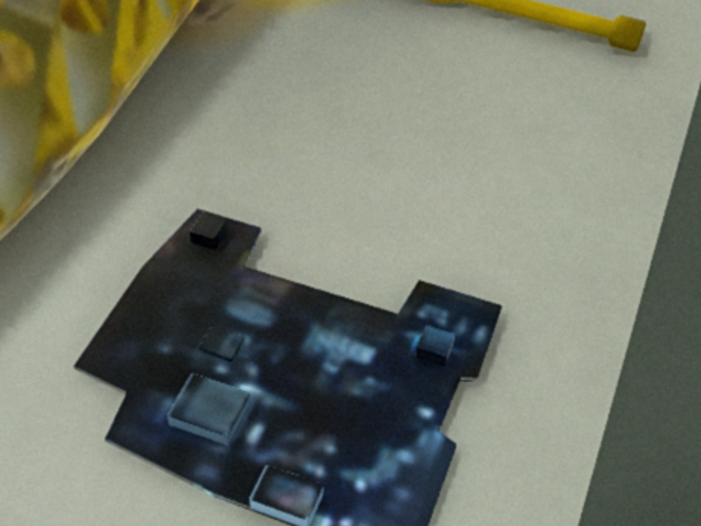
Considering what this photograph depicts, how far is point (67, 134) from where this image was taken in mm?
176

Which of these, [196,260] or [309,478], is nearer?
[309,478]

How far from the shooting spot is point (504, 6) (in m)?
0.231

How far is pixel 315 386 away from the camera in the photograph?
15.5 cm

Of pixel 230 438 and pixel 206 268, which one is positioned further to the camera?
pixel 206 268

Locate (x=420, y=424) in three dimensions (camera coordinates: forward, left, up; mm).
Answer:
(151, -11, -25)

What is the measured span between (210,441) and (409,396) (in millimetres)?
32

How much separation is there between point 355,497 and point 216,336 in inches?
1.40

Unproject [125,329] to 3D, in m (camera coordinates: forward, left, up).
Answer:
(0.161, 0.037, -0.011)

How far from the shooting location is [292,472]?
144 millimetres

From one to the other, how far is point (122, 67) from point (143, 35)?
0.034 ft

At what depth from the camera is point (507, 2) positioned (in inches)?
9.11

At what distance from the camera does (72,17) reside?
176 millimetres

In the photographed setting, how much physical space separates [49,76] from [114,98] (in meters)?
0.018

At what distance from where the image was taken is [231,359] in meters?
0.157

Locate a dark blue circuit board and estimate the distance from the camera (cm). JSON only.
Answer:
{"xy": [195, 353], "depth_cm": 15.8}

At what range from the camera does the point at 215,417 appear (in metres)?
0.147
